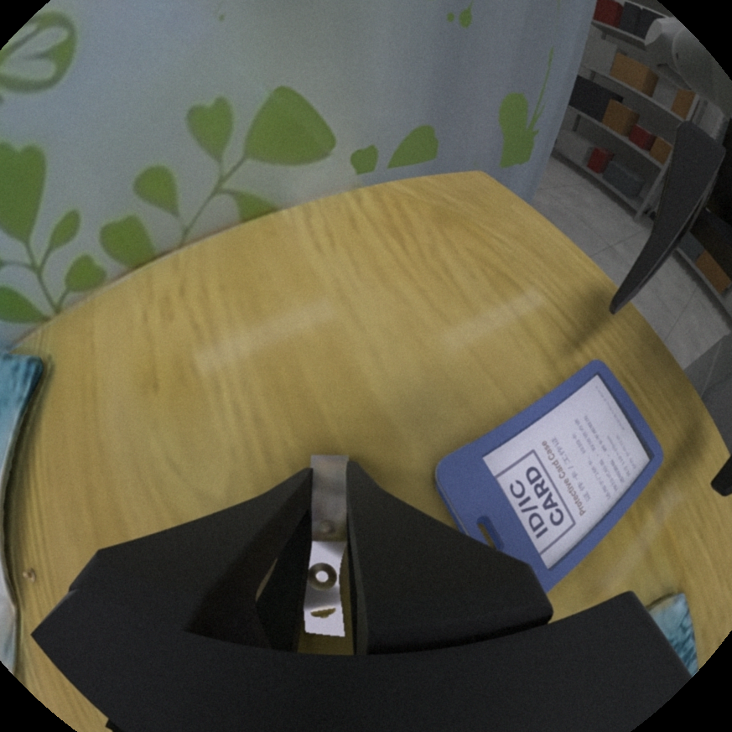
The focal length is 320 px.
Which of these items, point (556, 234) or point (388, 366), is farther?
point (556, 234)

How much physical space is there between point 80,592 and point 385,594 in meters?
0.04

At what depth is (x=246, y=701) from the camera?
0.61 inches

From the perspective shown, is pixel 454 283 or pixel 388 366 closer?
pixel 388 366

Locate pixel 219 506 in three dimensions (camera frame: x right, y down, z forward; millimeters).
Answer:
(-55, 54, 105)

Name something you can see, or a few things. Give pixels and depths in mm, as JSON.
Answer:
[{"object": "blue card case", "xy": [574, 442], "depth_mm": 115}]

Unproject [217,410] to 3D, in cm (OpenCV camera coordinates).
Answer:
(-6.2, 1.9, 12.4)

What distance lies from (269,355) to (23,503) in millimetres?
163

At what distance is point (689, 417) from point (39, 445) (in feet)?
1.24

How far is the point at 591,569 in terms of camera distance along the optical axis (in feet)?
0.31

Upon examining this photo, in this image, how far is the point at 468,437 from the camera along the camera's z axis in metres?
0.12

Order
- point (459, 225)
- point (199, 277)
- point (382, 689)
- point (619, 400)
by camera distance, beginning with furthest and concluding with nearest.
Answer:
1. point (459, 225)
2. point (199, 277)
3. point (619, 400)
4. point (382, 689)

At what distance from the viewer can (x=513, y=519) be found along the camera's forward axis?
9.9 centimetres

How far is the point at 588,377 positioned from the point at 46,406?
11.23 inches

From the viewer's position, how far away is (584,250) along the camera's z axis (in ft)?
4.56

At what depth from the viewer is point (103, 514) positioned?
0.10 m

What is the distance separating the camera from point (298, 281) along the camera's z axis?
6.31 inches

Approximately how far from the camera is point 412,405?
5.10 inches
